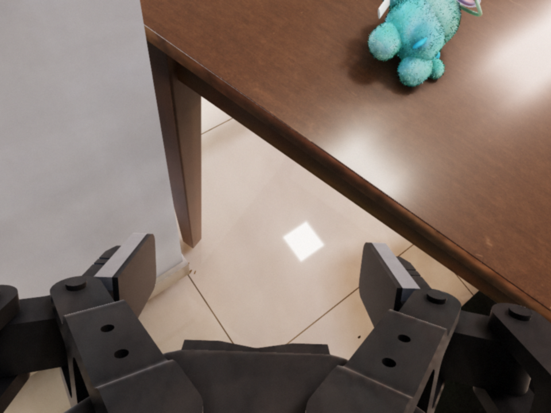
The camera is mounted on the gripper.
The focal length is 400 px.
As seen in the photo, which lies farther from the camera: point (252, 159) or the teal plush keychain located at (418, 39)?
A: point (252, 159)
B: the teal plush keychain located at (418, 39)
A
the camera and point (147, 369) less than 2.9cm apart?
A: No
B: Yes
A
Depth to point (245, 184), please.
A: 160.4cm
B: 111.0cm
B
